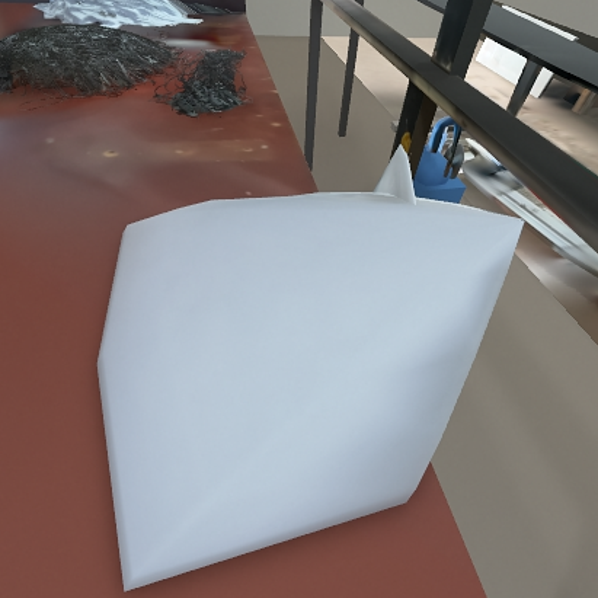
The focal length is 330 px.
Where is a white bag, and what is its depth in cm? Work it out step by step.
Position in the image: (208, 355)
Endpoints: (103, 413), (495, 301)
Size in the image = sqrt((495 - 103)^2 + (413 - 301)^2) = 408 px
Actual size: about 23.2 cm
Depth = focal length * actual size / size in the image = 330 * 23.2 / 408 = 18.8 cm
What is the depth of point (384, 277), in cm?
19.5
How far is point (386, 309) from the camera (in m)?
0.18
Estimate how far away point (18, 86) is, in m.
0.48
